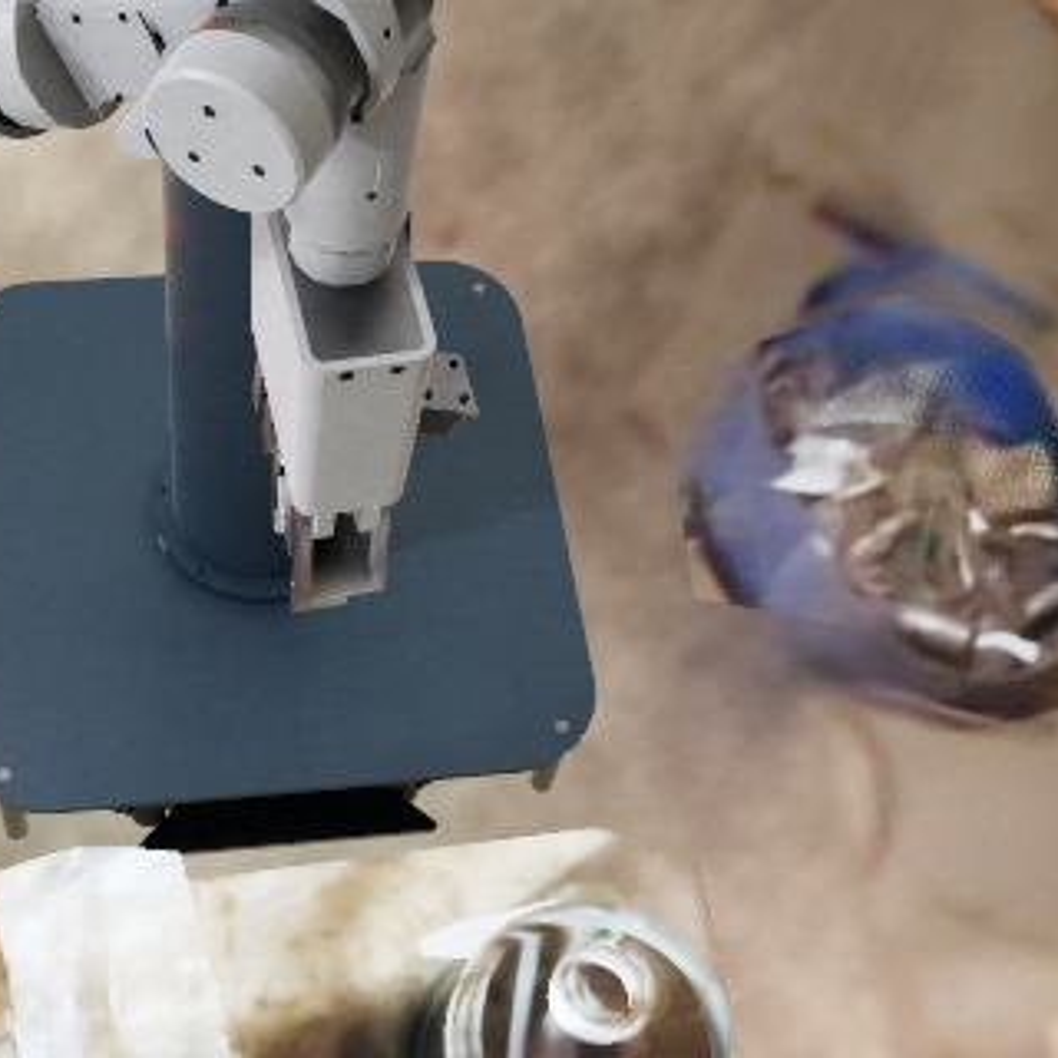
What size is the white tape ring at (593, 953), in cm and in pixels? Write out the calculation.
Real size: about 4.5 cm
Opposite edges: (596, 945), (596, 1043)
Size in the image = 1043 - 945 = 98 px
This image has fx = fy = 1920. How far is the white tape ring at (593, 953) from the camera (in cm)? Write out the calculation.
Distance from the camera = focal length * real size / size in the image = 1920 * 4.5 / 98 = 88.2 cm
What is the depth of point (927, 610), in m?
1.924
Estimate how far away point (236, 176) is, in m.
0.484
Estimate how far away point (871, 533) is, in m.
1.929
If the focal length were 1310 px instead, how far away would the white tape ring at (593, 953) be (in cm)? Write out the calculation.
Distance from the camera = focal length * real size / size in the image = 1310 * 4.5 / 98 = 60.2 cm
